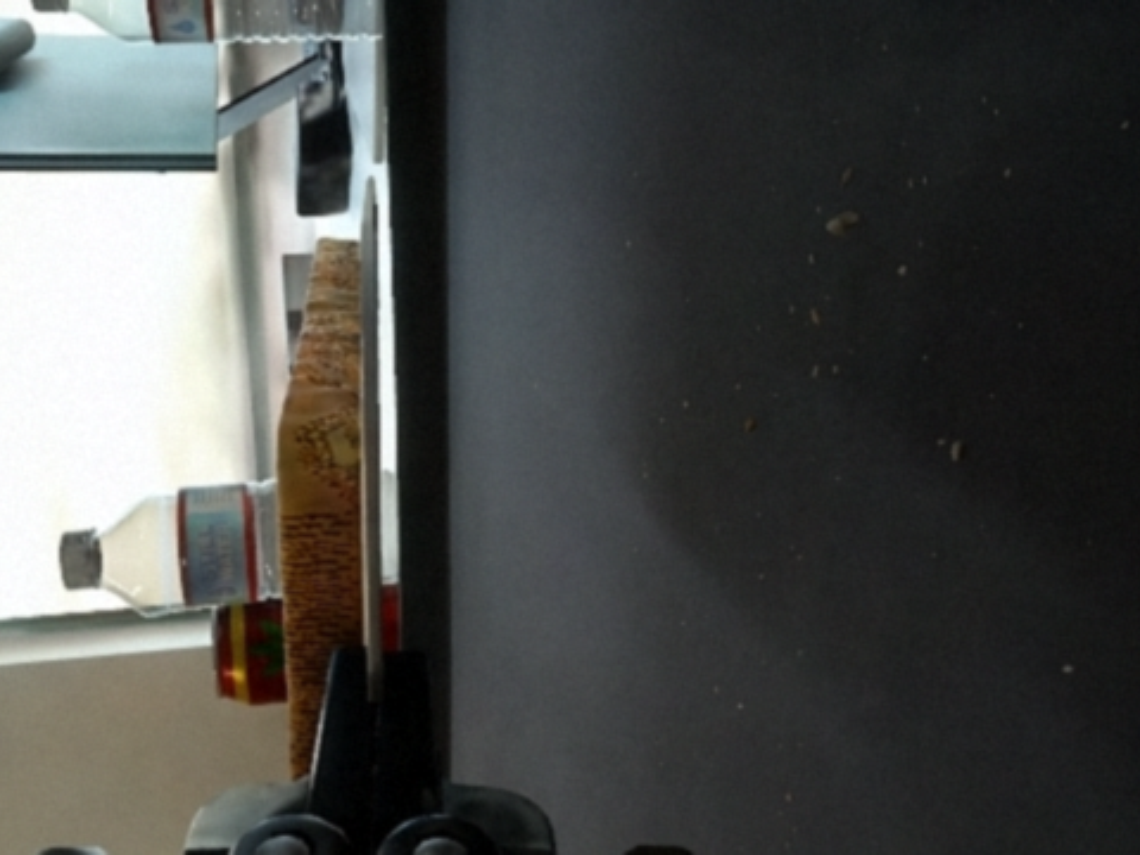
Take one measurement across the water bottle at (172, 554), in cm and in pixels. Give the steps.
Physical span: about 6.0 cm
Endpoints: (164, 494), (180, 610)
Apparent span = sqrt((180 - 164)^2 + (610 - 494)^2) = 117 px
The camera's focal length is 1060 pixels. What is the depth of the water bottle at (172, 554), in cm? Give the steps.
Depth = focal length * physical span / apparent span = 1060 * 6.0 / 117 = 54.4 cm
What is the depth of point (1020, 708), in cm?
11.9
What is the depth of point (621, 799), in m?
0.268
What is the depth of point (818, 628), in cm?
16.3
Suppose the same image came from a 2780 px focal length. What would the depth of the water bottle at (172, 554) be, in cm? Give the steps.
Depth = focal length * physical span / apparent span = 2780 * 6.0 / 117 = 142.6 cm
